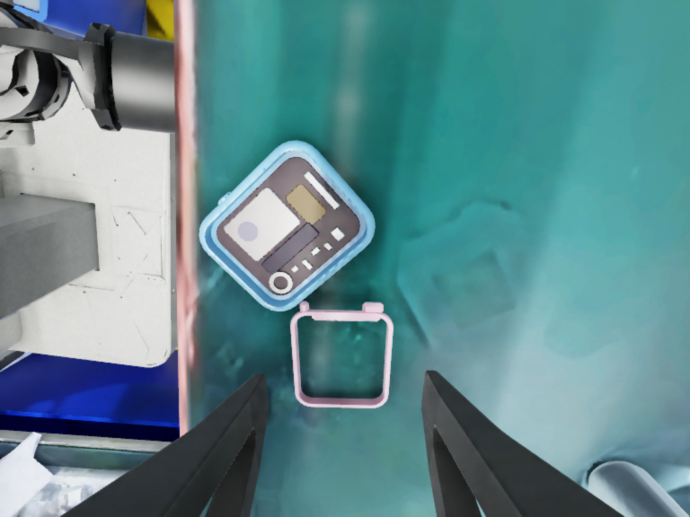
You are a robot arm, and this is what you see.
Say the depth of the blue watch case at [269, 247]. Reply in plain English. In camera coordinates, the blue watch case at [269, 247] has a depth of 0.118 m.
Determine whether pixel [233, 181] is positioned at a distance of less than 0.28 m from the camera. yes
I need to know: is pixel [159, 80] nearer the camera than pixel [191, 228] is? no
Can you tell me whether pixel [670, 310] or pixel [8, 286] is closer to the camera? Reply in plain English. Between pixel [670, 310] and pixel [8, 286], the one closer to the camera is pixel [670, 310].
